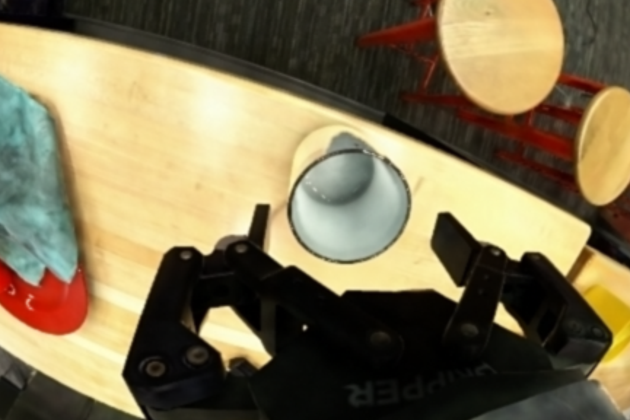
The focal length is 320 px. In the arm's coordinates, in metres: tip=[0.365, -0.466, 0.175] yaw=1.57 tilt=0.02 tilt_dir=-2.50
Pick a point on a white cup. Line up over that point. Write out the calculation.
White cup: at (350, 193)
Spot straight below the gripper: (332, 161)
Gap right in the picture ~ 0.018 m
Gap up in the picture ~ -0.026 m
Picture right, in the arm's axes = (cos(yaw), sin(yaw)) = (cos(1.57), sin(1.57)) = (0.001, 1.000)
Picture up, in the arm's axes = (-sin(yaw), cos(yaw)) = (-1.000, 0.001)
Move = gap right * picture right + gap up * picture up = 0.018 * (0.001, 1.000) + (-0.026) * (-1.000, 0.001) = (0.026, 0.018) m
Target = tip + move = (0.365, -0.466) + (0.026, 0.018) = (0.391, -0.448) m
Distance to move = sqrt(0.026**2 + 0.018**2) = 0.032 m
Lined up before the move (within 0.02 m)? 0.032 >= 0.02, so no
